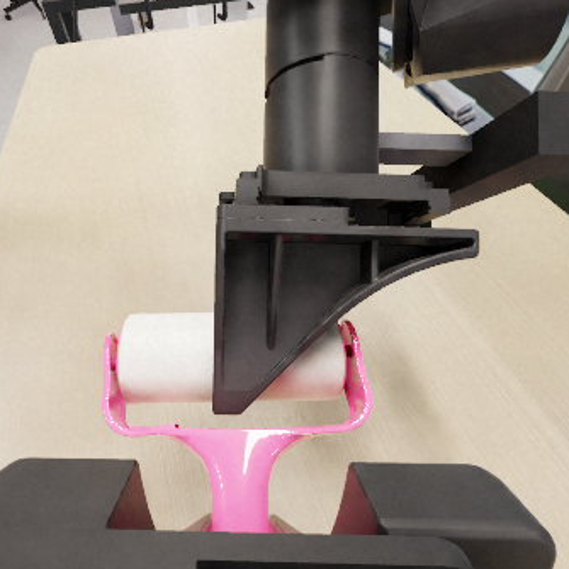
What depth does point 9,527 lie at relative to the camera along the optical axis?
0.033 meters

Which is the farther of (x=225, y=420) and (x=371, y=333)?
(x=371, y=333)

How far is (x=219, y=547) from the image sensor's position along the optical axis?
35mm

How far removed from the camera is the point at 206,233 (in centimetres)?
38.6

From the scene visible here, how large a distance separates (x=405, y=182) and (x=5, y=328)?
360 mm

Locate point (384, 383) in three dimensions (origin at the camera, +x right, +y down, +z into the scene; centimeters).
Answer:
(7.4, 7.9, 30.6)

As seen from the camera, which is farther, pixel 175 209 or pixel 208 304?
pixel 175 209

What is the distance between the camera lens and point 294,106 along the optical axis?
154mm

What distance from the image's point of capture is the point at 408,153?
18.4cm

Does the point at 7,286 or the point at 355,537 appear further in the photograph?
the point at 7,286

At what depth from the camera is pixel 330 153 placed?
151mm

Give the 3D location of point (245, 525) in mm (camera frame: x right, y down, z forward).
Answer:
(-16, 80, 115)

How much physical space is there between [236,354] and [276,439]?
35 mm

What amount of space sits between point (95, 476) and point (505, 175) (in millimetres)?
194

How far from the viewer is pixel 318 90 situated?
0.152m

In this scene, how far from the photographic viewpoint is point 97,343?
29.0 cm

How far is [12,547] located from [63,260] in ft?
1.272

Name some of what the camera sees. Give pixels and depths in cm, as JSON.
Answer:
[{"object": "pink lint roller handle", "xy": [242, 473], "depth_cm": 12.2}, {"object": "white cylindrical roll", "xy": [146, 347], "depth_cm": 14.0}]
